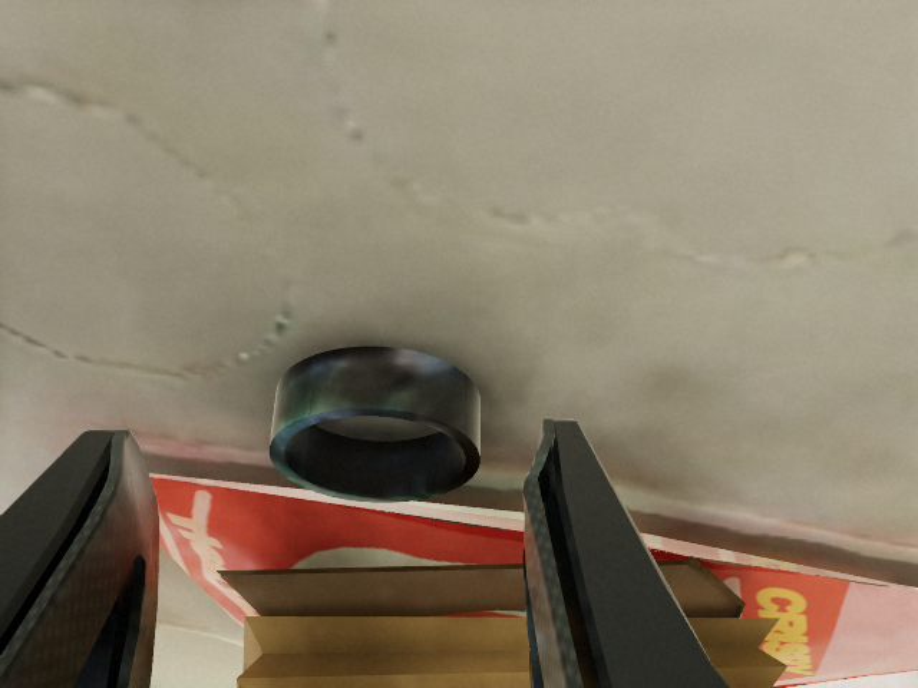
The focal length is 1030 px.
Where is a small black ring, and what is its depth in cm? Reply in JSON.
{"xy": [367, 475], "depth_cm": 11.5}
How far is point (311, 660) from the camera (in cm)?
12.4
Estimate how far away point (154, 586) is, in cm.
10.1
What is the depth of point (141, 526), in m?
0.09
